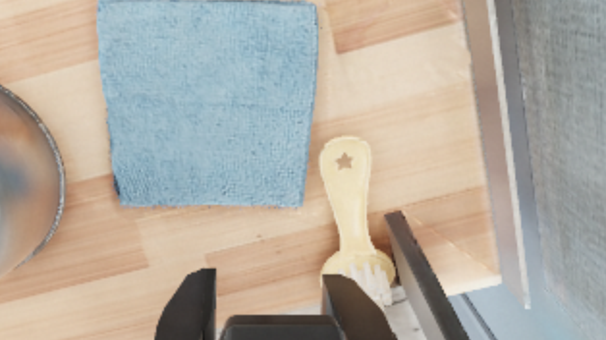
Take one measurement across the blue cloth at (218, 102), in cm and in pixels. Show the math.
Real span ≈ 10.4 cm
Opposite edges: (106, 101), (314, 103)
Span in the image = sqrt((314 - 106)^2 + (103 - 101)^2) = 208 px
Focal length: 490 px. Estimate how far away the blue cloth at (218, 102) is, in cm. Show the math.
Depth = focal length * real span / span in the image = 490 * 10.4 / 208 = 24.5 cm
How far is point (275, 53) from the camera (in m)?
0.24
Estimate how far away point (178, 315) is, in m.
0.15
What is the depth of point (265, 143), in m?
0.25
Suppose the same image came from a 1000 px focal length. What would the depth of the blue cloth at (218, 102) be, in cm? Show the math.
Depth = focal length * real span / span in the image = 1000 * 10.4 / 208 = 50.0 cm
